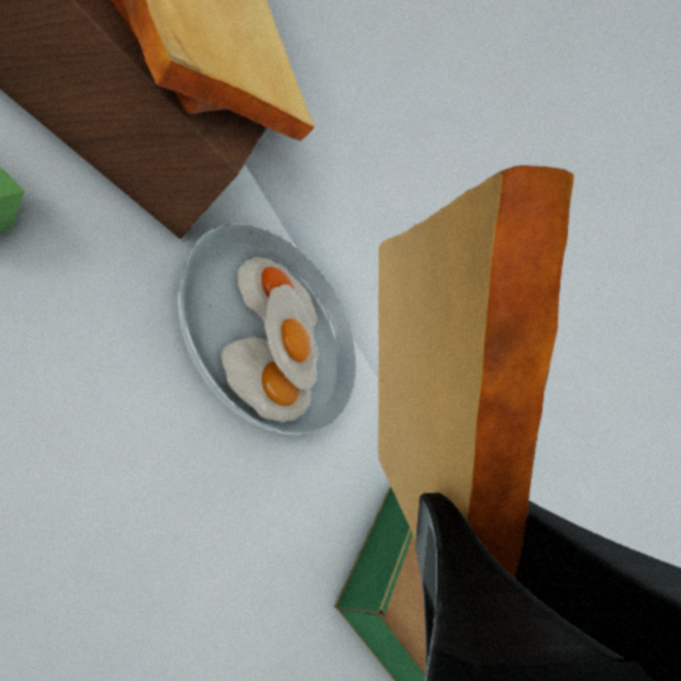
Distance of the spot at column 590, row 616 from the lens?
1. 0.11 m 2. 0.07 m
2
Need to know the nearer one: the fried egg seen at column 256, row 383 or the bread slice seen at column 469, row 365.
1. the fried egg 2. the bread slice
2
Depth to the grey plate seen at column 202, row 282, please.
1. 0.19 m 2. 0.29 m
2
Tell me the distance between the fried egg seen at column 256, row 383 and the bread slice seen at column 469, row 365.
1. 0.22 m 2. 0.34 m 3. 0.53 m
1
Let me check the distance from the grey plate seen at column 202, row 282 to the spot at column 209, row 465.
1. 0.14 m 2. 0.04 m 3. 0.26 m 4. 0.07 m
1
